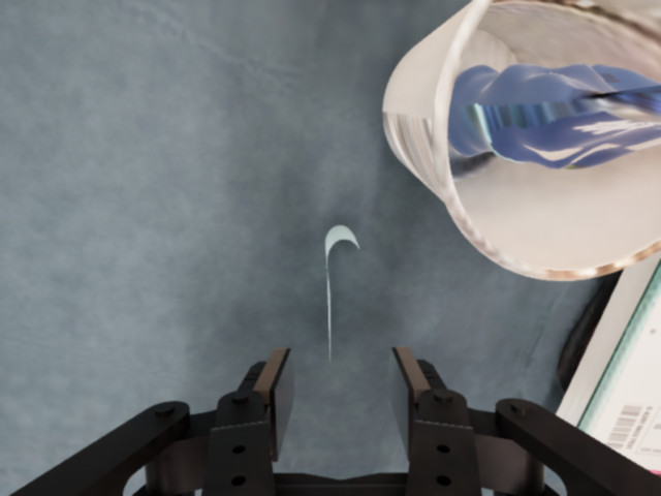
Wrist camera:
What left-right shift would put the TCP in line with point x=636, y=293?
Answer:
Just about 13.2 centimetres right.
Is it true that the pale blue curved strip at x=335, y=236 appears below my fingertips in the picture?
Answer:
No.
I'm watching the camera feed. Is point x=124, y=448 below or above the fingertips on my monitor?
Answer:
In the 2D image, point x=124, y=448 is below the fingertips.
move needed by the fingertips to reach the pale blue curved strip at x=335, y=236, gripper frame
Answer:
You'd move 0.3 centimetres left, 5.1 centimetres up and 2.1 centimetres forward.
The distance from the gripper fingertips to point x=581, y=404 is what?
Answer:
I estimate 13.7 centimetres.
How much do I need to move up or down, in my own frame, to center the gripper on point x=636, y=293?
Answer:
Shift 2.4 centimetres up to line up.
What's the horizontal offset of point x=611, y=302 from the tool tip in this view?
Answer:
Close to 13.0 centimetres right.
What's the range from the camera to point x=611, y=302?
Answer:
Its depth is about 19.0 centimetres.
